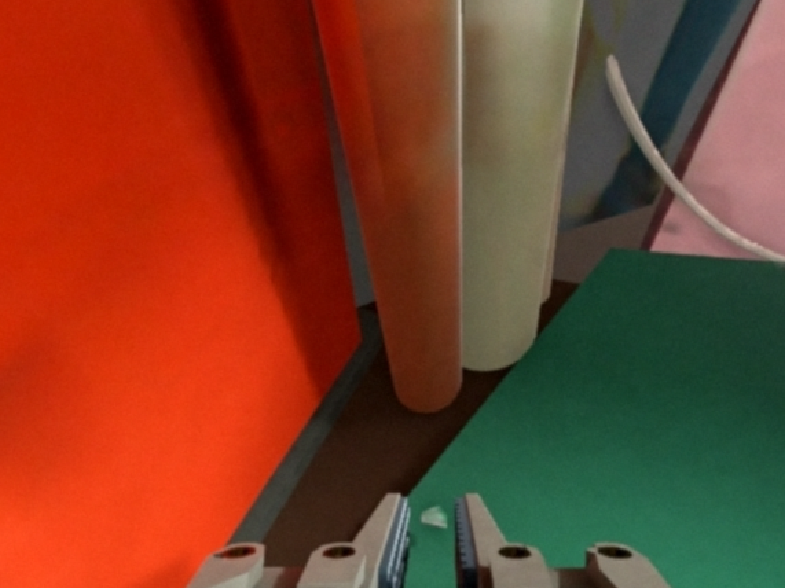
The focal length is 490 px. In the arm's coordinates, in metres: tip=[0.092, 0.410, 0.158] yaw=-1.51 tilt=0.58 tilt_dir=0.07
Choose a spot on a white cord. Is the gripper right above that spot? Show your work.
White cord: at (635, 124)
Where the gripper would land: (435, 575)
Error right in the picture ≈ 0.115 m
Error up in the picture ≈ 0.218 m
Picture right, in the arm's axes = (cos(yaw), sin(yaw)) = (cos(-1.51), sin(-1.51)) = (0.061, -0.998)
Picture up, in the arm's axes = (-sin(yaw), cos(yaw)) = (0.998, 0.061)
Move = error right × picture right + error up × picture up = 0.115 × (0.061, -0.998) + 0.218 × (0.998, 0.061) = (0.225, -0.101) m
New position = tip + move = (0.092, 0.410) + (0.225, -0.101) = (0.317, 0.309) m
Distance to move = √(0.225² + (-0.101)²) = 0.247 m
Lined up (within 0.02 m)? 0.247 ≥ 0.02, so no
